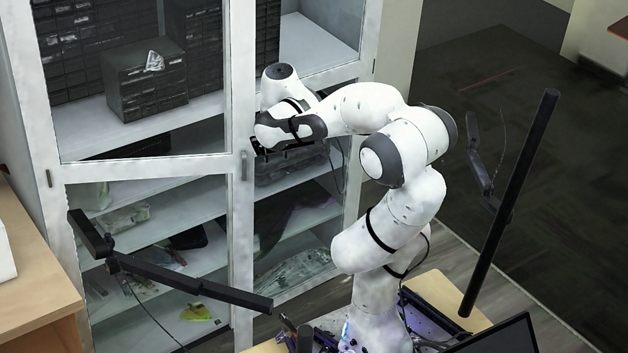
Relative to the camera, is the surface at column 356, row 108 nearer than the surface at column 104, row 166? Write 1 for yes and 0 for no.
1
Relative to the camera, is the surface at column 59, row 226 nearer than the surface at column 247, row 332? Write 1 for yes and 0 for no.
1
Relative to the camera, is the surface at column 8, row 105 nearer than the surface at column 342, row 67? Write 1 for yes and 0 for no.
1
